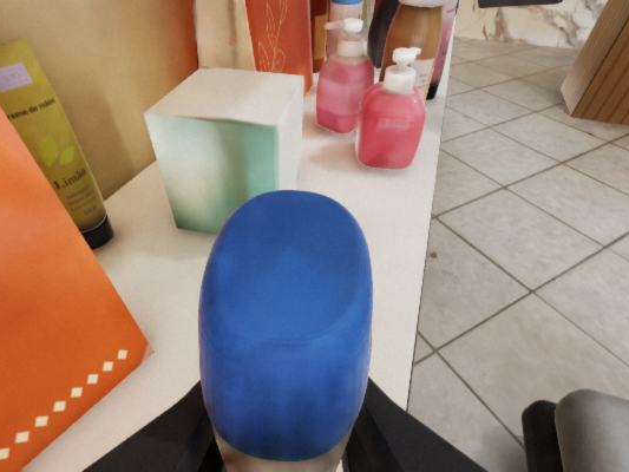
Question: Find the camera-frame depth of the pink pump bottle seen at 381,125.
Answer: 337 millimetres

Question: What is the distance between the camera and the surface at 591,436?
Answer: 442 millimetres

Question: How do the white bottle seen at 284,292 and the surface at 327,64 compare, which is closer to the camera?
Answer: the white bottle seen at 284,292

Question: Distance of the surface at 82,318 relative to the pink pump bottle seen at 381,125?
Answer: 289 millimetres

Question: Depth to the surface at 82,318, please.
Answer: 166 millimetres

